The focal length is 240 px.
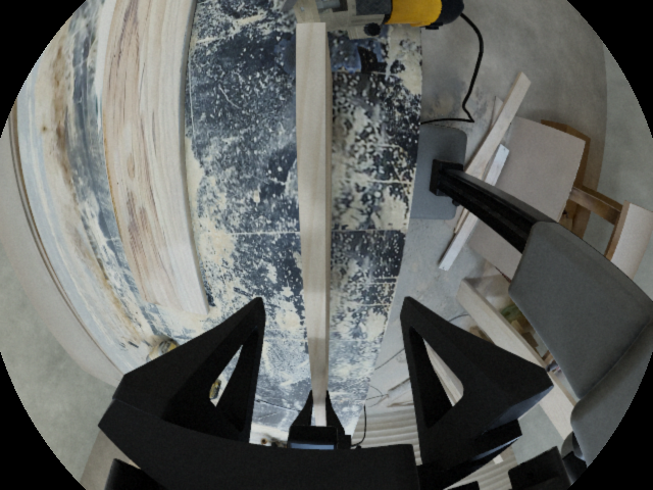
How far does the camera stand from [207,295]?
428 mm

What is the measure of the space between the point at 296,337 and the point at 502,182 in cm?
140.0

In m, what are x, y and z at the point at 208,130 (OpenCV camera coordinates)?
(-0.169, -0.165, 0.283)

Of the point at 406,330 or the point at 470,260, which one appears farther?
the point at 470,260

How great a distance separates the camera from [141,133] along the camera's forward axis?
0.850 ft

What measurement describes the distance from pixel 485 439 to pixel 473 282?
185.4cm

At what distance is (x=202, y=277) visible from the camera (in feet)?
1.33

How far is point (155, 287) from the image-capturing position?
0.40 metres

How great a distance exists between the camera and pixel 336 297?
422mm

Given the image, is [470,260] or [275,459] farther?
[470,260]

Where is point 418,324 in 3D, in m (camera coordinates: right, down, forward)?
(0.038, 0.033, 0.089)

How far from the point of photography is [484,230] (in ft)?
4.09

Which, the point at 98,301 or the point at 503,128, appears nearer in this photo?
the point at 98,301

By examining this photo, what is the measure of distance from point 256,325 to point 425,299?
1729mm

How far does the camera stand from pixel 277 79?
25.4 cm

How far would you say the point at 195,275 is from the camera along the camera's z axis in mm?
382

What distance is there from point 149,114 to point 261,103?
18.1 centimetres
